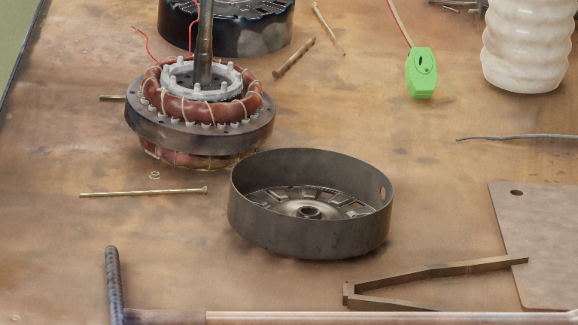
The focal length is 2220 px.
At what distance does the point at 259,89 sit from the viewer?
6.574 ft

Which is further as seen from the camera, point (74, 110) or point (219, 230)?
point (74, 110)

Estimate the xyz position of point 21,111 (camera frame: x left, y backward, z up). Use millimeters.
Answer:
(250, -2081, 48)

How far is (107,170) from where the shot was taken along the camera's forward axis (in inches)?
78.10

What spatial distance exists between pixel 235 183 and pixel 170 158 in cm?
9.5

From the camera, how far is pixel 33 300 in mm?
1761

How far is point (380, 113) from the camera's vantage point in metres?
2.142

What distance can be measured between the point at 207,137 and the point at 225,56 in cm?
28.8

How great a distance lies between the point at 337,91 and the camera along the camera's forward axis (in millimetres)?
2181

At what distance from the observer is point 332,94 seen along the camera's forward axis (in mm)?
2174

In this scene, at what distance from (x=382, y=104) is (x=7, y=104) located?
363 millimetres

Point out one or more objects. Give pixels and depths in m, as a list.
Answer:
- loose wire [537,137]: 2.106 m
- grey motor end cap [308,218]: 1.888 m
- stator ring [251,120]: 1.991 m
- green block [418,83]: 2.163 m
- bent metal strap [452,270]: 1.851 m
- long brass bolt [314,5]: 2.358 m

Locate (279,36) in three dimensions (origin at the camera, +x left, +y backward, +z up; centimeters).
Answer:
(1.0, -225.1, 12.8)

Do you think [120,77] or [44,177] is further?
[120,77]

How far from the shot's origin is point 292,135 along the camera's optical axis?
2.083m

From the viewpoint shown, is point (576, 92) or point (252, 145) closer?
point (252, 145)

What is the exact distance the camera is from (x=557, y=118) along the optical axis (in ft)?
7.104

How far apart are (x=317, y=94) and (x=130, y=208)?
319 mm
